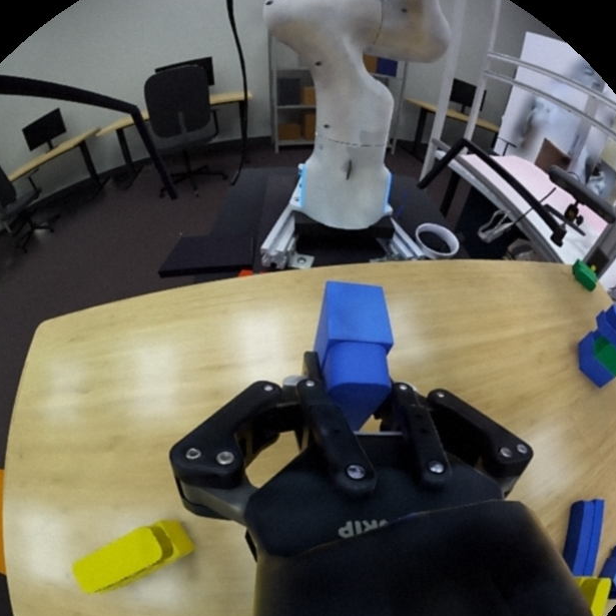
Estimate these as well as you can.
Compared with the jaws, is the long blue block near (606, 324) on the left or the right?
Right
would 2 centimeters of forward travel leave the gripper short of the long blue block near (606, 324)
Yep
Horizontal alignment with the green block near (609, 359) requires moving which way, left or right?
Right
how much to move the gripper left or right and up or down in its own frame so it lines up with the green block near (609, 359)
43.1 centimeters right, then 2.3 centimeters down
